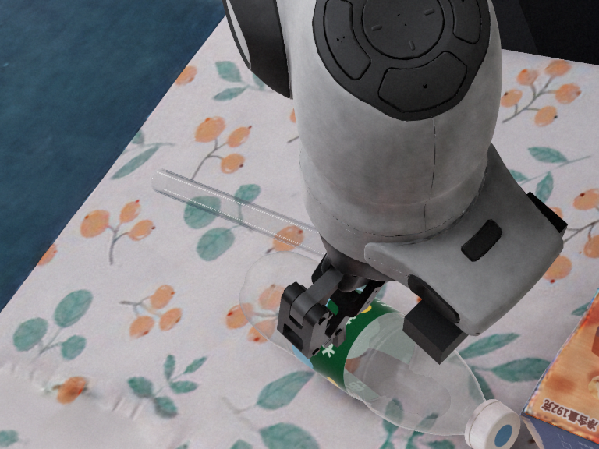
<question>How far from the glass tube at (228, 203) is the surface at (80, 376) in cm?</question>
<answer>~17.2 cm</answer>
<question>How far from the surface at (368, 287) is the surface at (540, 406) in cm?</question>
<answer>~15.1 cm</answer>
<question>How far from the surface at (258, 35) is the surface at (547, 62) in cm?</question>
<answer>~53.9 cm</answer>
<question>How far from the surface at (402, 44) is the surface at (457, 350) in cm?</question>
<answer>~45.4 cm</answer>
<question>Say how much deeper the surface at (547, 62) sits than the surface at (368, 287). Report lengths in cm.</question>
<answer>~32.5 cm</answer>
